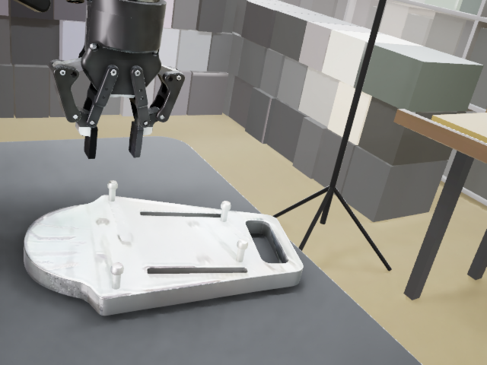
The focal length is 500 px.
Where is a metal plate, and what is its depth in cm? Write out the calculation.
Position in the image: (163, 250)
Endpoints: (23, 261), (278, 221)
Span in the image = √((278 − 23)² + (261 − 221)²) = 258 px
True span ≈ 28.3 cm
Distance from the camera = focal length × true span / span in the image = 500 × 28.3 / 258 = 54.8 cm
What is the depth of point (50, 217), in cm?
53.1
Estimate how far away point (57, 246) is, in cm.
48.6
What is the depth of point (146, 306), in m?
0.455
